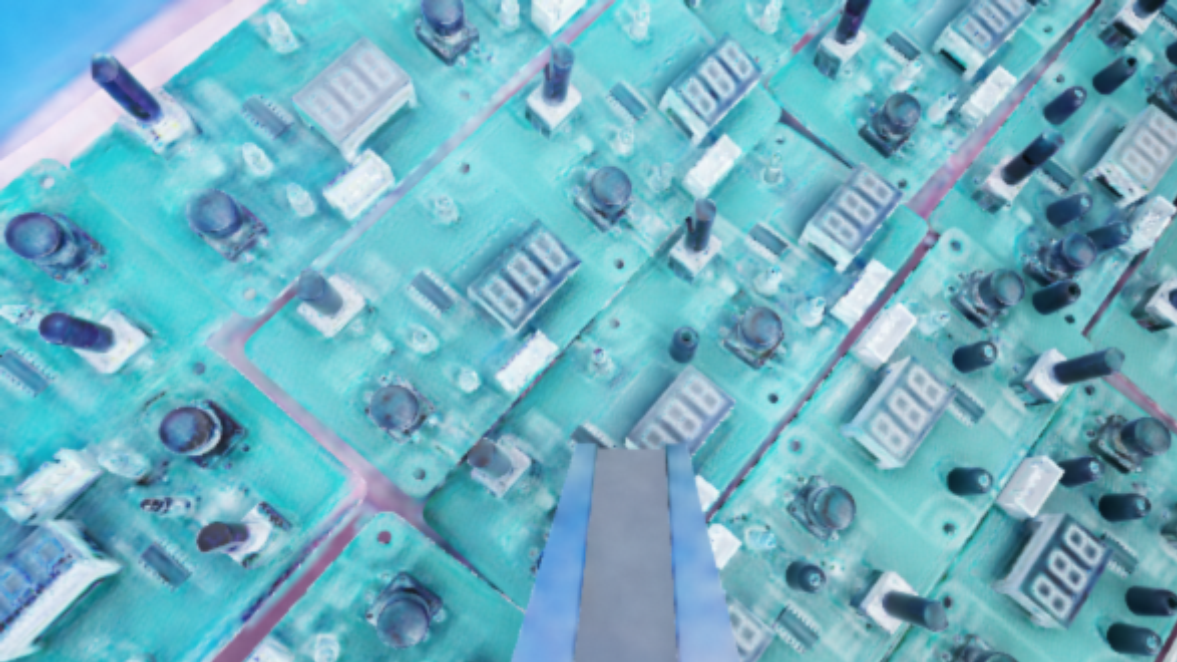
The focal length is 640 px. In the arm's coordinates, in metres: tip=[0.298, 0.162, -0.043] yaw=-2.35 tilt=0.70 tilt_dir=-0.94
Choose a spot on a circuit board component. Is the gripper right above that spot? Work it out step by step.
Circuit board component: pixel (251, 504)
Going straight down, the gripper lands at: (621, 497)
Offset right in the picture: about -0.079 m
Offset up in the picture: about -0.001 m
Picture right, in the arm's axes = (cos(yaw), sin(yaw)) = (cos(-2.35), sin(-2.35)) = (-0.703, -0.711)
Picture up, in the arm's axes = (-sin(yaw), cos(yaw)) = (0.711, -0.703)
Move = offset right * picture right + offset up * picture up = -0.079 * (-0.703, -0.711) + (-0.001) * (0.711, -0.703) = (0.055, 0.057) m
Target = tip + move = (0.298, 0.162) + (0.055, 0.057) = (0.353, 0.219) m
Length of the move = sqrt(0.055^2 + 0.057^2) = 0.079 m
Lined up (within 0.02 m)? 0.079 >= 0.02, so no
